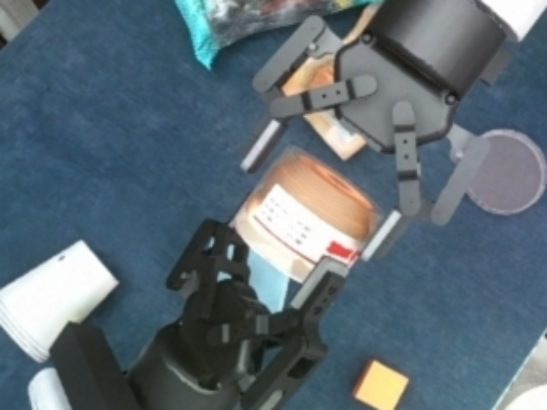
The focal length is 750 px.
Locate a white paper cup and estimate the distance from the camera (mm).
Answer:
(37, 311), 653 mm

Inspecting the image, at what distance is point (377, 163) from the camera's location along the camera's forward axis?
734mm

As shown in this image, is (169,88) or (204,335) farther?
(169,88)

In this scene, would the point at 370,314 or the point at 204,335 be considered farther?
the point at 370,314

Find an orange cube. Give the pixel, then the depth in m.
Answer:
(369,389), 0.657 m

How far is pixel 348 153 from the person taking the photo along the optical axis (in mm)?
726

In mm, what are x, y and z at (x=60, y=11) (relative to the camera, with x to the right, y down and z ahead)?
(-212, -195, 772)

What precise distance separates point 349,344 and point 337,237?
0.266 m

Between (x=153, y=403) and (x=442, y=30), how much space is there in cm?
29.3

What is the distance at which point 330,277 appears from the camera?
0.456 m

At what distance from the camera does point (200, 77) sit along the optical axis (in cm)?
75.6

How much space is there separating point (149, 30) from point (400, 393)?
0.430 meters

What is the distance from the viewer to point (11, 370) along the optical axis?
0.704 meters

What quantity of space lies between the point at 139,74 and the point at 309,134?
179 millimetres

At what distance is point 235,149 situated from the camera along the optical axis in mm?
740

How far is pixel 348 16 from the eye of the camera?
766mm

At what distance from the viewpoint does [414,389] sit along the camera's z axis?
69.0cm

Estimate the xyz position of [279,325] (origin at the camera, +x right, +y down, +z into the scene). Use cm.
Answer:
(0.4, 7.4, 46.6)

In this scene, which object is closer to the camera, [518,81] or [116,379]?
[116,379]
